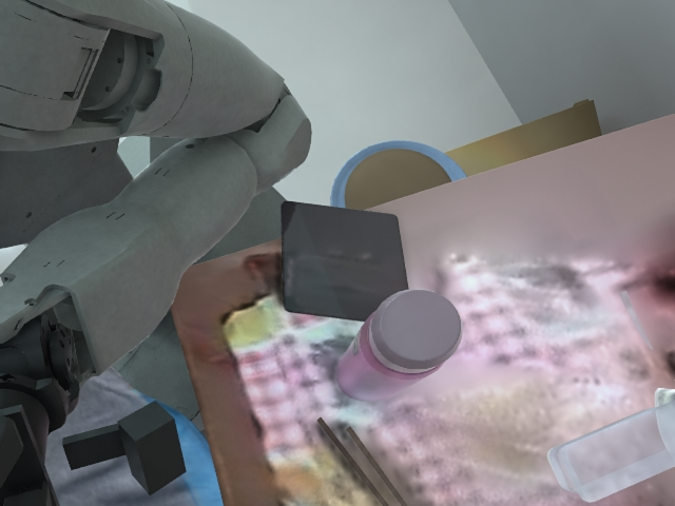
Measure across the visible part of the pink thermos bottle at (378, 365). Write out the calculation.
Actual size ≈ 6.7 cm
Endpoints: (350, 345), (408, 387)
Size in the image = √((408 − 350)² + (387 − 345)²) = 72 px
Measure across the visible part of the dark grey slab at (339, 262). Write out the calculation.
Actual size ≈ 15.7 cm
Endpoints: (281, 255), (405, 271)
Size in the image = √((405 − 281)² + (271 − 255)²) = 125 px
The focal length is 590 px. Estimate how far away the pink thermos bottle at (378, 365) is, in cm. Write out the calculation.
Depth = focal length × actual size ÷ size in the image = 590 × 6.7 ÷ 72 = 54.9 cm
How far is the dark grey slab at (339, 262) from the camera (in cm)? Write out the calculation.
Depth = focal length × actual size ÷ size in the image = 590 × 15.7 ÷ 125 = 74.1 cm
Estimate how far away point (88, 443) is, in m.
0.338
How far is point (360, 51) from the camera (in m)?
1.845
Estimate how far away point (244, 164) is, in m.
0.623
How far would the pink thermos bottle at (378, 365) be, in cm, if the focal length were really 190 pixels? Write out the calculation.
Depth = focal length × actual size ÷ size in the image = 190 × 6.7 ÷ 72 = 17.7 cm
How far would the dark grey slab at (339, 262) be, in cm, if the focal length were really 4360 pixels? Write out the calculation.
Depth = focal length × actual size ÷ size in the image = 4360 × 15.7 ÷ 125 = 547.6 cm
